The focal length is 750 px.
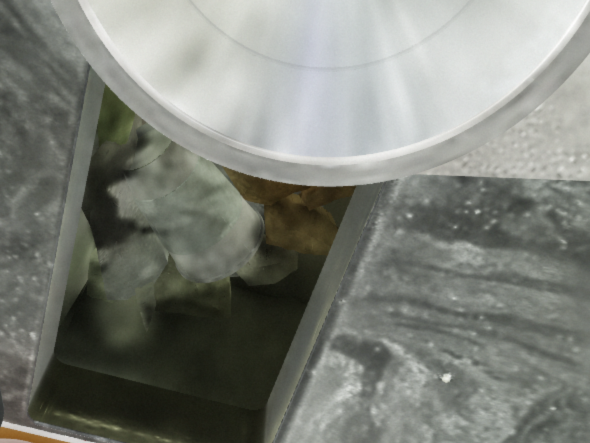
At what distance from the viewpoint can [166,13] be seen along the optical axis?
6.14 inches

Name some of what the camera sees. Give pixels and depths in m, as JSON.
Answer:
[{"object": "metal filter cone", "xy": [538, 28], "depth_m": 0.147}, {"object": "coffee dripper", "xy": [467, 5], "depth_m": 0.161}]

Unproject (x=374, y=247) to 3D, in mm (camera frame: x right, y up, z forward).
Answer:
(38, -12, 359)

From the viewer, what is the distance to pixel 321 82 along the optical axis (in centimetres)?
16.6

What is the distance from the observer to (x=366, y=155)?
0.15 meters

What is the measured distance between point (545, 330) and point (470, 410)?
0.206 ft

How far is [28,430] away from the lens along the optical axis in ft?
1.38

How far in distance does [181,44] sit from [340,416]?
0.30 meters

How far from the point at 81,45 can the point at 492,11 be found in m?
0.08

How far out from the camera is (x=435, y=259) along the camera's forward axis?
36.2 centimetres

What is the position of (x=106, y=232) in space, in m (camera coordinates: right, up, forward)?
(-0.147, -0.009, 0.581)

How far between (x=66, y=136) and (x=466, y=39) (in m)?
0.22

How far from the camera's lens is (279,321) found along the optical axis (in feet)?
2.43

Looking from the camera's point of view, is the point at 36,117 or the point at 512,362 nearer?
the point at 36,117

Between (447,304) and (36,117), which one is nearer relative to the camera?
(36,117)

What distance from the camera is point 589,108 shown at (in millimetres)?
149

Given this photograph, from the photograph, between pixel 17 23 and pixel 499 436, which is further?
pixel 499 436

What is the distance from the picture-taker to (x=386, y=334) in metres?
0.38
